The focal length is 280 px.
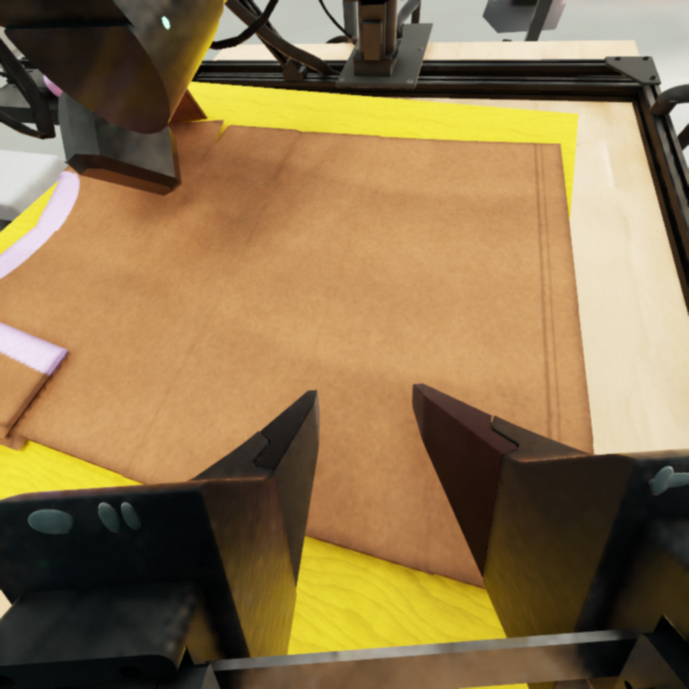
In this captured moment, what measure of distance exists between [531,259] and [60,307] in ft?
1.019

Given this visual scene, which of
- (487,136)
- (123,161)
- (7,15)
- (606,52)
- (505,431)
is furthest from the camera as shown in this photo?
(606,52)

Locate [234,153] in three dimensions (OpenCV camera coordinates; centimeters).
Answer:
(-9.7, -16.9, 25.1)

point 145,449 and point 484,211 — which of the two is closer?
point 145,449

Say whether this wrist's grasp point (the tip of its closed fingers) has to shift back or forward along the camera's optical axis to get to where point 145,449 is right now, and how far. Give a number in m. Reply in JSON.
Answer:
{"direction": "forward", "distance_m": 0.037}

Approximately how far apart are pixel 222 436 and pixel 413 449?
96mm

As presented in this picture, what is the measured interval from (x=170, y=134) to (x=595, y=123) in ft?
1.735

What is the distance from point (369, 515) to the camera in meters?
0.124

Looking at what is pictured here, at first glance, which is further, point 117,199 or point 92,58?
point 117,199

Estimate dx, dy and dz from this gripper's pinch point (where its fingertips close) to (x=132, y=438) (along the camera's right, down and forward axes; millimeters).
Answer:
(-120, 28, 41)

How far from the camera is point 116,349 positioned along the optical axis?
0.174 meters

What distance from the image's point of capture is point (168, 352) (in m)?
0.170

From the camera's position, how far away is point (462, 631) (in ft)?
0.357

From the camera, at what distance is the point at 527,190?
19.8cm

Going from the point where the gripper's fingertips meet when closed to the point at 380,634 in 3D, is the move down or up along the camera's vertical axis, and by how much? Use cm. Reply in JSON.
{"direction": "down", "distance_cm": 9.2}

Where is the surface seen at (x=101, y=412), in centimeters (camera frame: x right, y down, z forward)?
(-13.5, 3.8, 15.7)

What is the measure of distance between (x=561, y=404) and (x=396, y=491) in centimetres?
9.0

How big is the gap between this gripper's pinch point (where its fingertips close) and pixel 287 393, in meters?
0.058

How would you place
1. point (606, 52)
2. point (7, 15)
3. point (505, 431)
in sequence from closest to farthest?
point (505, 431)
point (7, 15)
point (606, 52)

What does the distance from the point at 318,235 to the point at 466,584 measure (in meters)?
0.205

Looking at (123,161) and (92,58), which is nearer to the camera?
(92,58)

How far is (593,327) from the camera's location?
0.868ft

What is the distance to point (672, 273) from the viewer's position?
0.922 ft

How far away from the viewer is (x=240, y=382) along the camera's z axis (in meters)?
0.157

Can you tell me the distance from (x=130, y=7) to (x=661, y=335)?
40.3 centimetres

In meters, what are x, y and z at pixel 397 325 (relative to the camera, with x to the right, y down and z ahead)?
(0.031, -0.011, 0.163)

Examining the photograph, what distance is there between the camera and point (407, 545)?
0.118 meters
